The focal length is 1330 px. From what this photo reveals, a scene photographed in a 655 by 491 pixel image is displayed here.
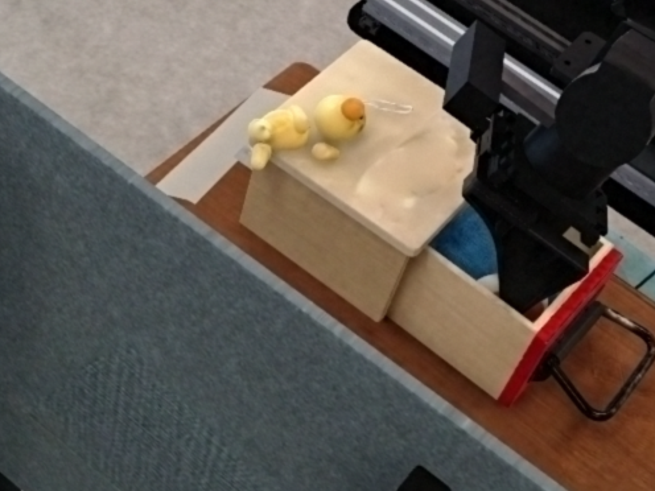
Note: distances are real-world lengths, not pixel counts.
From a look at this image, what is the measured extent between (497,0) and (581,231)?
1.400ft

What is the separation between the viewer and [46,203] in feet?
2.350

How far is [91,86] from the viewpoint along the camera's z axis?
198.8 centimetres

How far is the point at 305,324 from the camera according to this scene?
2.077 feet

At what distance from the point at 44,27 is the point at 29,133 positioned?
1.414 meters

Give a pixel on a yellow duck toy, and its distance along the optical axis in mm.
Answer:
(292, 123), 922 mm

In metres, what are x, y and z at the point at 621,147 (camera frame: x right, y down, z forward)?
(0.169, -0.057, 0.763)

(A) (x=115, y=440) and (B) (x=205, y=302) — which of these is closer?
(B) (x=205, y=302)

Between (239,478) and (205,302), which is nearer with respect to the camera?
(205,302)

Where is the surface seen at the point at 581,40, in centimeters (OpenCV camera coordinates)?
(22.8, -18.4, 118.8)

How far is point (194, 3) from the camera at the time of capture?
2.150 meters

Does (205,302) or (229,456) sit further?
(229,456)

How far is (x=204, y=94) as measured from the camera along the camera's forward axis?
202.8cm

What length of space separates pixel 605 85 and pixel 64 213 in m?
0.312

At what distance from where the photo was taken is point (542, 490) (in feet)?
1.953

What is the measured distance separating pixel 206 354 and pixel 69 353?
132 millimetres

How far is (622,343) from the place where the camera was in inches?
40.40

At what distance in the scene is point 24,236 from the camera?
752 mm
